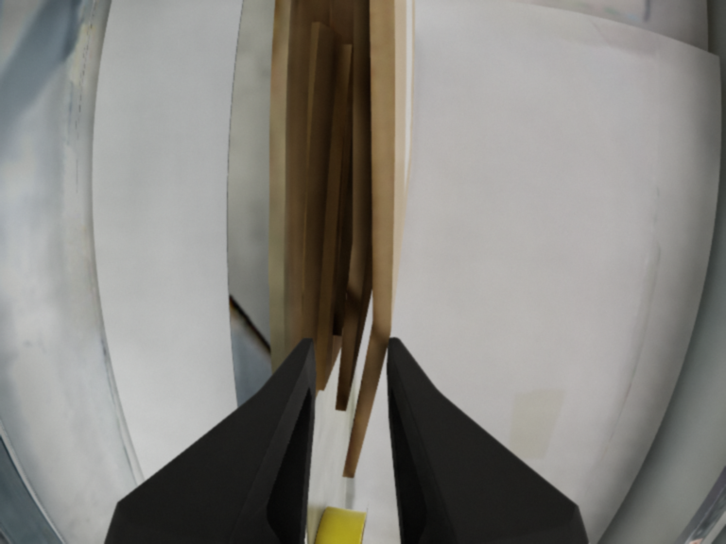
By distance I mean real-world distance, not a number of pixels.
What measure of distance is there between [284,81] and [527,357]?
13.79 inches

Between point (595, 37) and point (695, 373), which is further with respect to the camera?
point (695, 373)

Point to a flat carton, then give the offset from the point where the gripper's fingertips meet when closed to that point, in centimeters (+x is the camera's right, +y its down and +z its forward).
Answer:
[386,194], offset (0.9, -4.3, -2.7)

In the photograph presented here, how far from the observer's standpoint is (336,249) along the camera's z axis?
0.165m

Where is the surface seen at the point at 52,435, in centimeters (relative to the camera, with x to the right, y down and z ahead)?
(-43.4, 22.9, 36.2)

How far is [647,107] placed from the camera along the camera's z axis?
271 millimetres

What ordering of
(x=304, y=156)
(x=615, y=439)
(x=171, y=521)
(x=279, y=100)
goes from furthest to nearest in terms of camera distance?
1. (x=615, y=439)
2. (x=304, y=156)
3. (x=279, y=100)
4. (x=171, y=521)

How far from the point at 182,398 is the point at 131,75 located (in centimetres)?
45.4

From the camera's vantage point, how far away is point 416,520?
8.0cm

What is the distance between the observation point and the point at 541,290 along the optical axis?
0.339 metres

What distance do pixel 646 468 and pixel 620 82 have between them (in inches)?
17.97

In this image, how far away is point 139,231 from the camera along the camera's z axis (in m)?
0.428

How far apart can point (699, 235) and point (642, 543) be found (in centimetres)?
37.9

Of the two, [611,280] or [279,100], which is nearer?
[279,100]

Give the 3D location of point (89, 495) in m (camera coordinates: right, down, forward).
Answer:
(-0.439, 0.359, 0.413)

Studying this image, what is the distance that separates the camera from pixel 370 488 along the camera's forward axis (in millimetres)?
436

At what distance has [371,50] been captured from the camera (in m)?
0.069

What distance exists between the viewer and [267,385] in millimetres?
78
